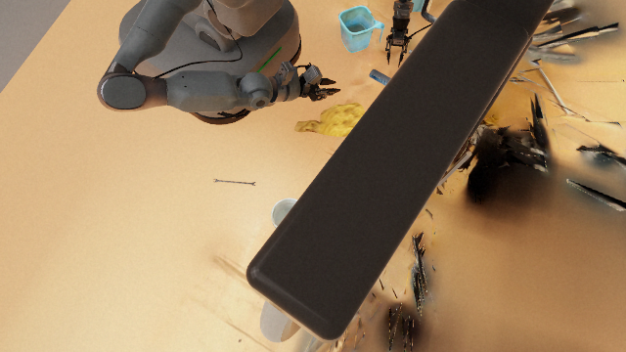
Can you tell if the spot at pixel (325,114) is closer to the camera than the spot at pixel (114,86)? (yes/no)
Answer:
no
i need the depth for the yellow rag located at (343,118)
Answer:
1.74 m
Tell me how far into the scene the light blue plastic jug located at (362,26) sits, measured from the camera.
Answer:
1.90 m
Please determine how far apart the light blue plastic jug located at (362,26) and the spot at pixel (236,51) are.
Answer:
0.63 m
